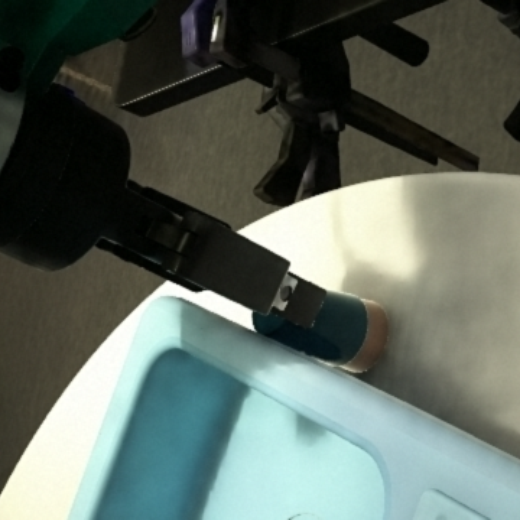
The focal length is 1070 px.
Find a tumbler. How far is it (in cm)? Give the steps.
Pixel: (367, 360)
Opposite edges: (358, 372), (379, 305)
Span in the image = sqrt((379 - 358)^2 + (372 - 305)^2) = 70 px
Real span ≈ 3.9 cm
Distance = focal length * real span / span in the image = 1070 * 3.9 / 70 = 59.6 cm
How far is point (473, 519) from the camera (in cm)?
38.5
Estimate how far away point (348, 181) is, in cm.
236.6
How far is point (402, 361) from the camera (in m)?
0.577
